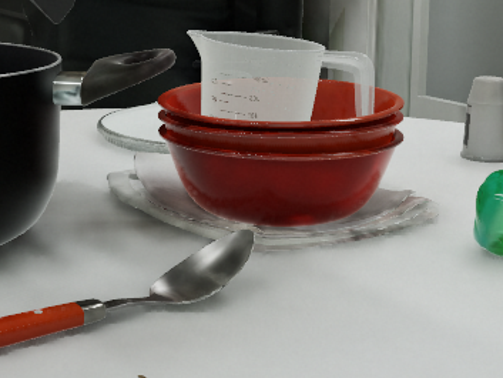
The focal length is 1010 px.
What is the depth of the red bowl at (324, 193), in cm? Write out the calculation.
Physical size ~ 12.9 cm
Opposite edges: (178, 174), (381, 178)
Size in pixels = sqrt((381 - 178)**2 + (178 - 174)**2) = 203 px
Depth = focal length * physical size / size in pixels = 1010 * 12.9 / 203 = 64.2 cm
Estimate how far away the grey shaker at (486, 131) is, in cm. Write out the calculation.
Physical size ~ 7.4 cm
Opposite edges: (486, 75), (486, 162)
Size in pixels = 162 - 75 = 87 px
Depth = focal length * physical size / size in pixels = 1010 * 7.4 / 87 = 85.9 cm
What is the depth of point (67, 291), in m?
0.53
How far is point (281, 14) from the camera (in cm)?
135.4
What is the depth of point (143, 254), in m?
0.59
